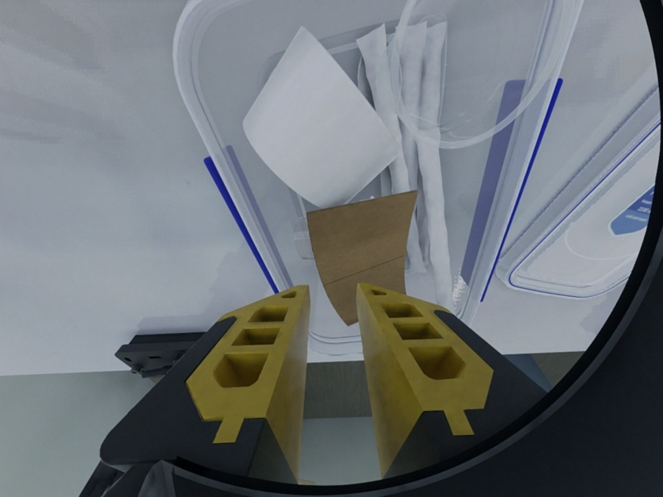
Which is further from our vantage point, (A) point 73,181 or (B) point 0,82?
(A) point 73,181

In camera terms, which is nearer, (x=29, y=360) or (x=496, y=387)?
(x=496, y=387)

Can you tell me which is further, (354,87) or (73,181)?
(73,181)

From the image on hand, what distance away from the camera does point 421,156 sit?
0.123 m

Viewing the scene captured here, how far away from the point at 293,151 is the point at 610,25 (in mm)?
176

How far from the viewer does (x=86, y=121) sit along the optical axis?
0.130m

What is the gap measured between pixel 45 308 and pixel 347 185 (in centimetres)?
36.7

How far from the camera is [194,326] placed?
0.860 feet

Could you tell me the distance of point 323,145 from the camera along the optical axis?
0.079 meters

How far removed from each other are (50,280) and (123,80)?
0.226 meters

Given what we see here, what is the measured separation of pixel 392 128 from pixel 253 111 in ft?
0.241

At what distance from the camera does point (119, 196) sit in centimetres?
15.9

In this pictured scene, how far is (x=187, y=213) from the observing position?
0.168m

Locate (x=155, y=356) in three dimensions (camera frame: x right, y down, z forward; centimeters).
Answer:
(-21.6, 13.3, 26.2)

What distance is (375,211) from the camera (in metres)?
0.106

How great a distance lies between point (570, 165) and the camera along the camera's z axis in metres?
0.150

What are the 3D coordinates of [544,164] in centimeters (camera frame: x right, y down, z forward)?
(15.0, -5.9, 15.0)
